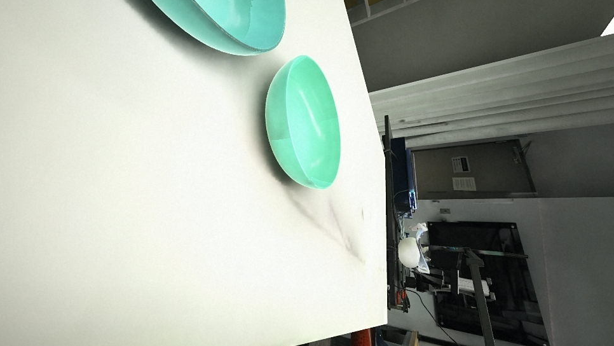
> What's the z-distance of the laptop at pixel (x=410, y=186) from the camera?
about 1.328 m
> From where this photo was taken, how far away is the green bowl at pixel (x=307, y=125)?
about 0.302 m
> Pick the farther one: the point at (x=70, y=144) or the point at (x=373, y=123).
the point at (x=373, y=123)
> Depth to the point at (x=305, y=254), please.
about 0.276 m
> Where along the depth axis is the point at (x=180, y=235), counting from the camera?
about 0.132 m
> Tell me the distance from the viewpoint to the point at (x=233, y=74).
about 0.184 m
